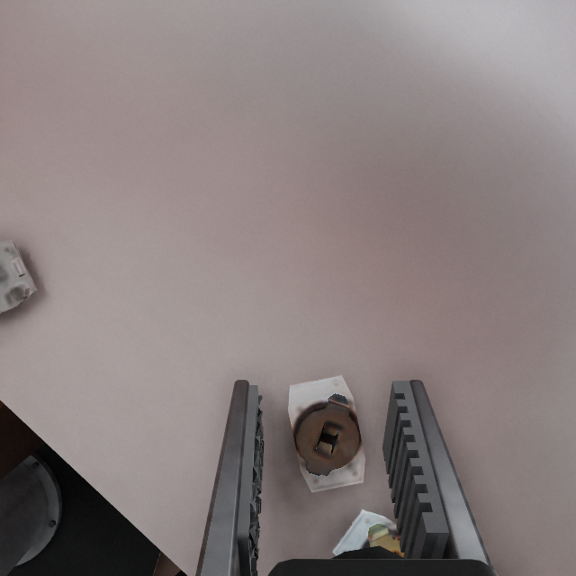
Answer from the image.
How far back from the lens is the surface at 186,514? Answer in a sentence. It's roughly 6.0 inches from the lens.
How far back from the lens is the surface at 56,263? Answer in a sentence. It's roughly 5.8 inches from the lens.
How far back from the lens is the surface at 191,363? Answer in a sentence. It's roughly 5.8 inches from the lens.
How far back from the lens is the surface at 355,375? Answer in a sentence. It's roughly 5.9 inches from the lens.
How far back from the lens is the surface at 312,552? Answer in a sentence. It's roughly 6.0 inches from the lens.
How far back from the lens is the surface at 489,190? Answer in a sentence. It's roughly 5.7 inches from the lens.
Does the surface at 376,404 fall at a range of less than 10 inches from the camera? Yes.
